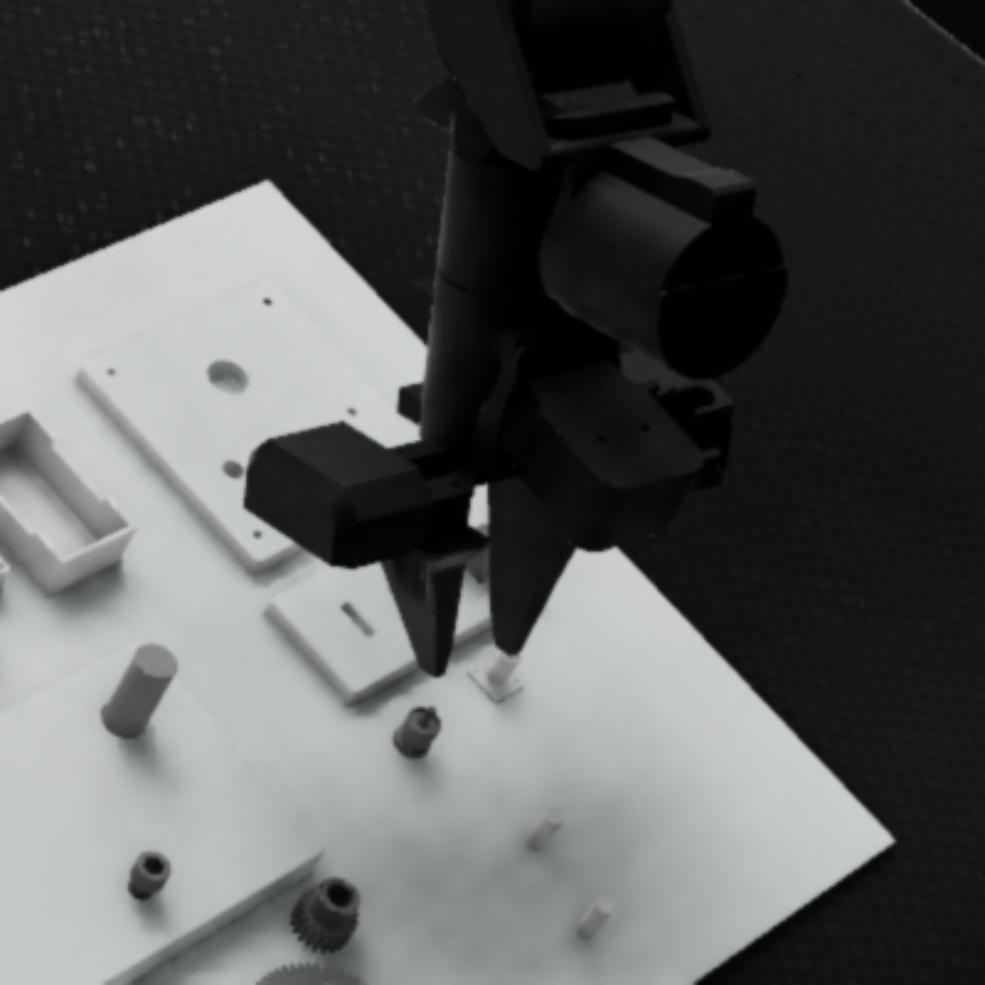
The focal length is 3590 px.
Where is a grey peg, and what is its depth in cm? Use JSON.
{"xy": [136, 705], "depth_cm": 127.2}
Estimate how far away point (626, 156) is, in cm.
118.9
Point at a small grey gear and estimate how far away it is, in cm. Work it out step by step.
Pixel: (338, 914)
Edges: (305, 947), (349, 881)
Size in the image = sqrt((349 - 305)**2 + (947 - 881)**2) = 79 px
Physical size ~ 2.8 cm
Distance = focal length * physical size / size in the image = 3590 * 2.8 / 79 = 127.2 cm
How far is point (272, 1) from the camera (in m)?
1.62
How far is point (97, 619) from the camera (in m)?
1.34
